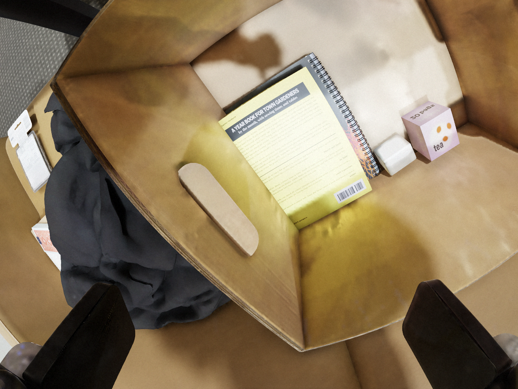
The width across the yellow book seen at column 275, row 148 works out to 0.14 m.
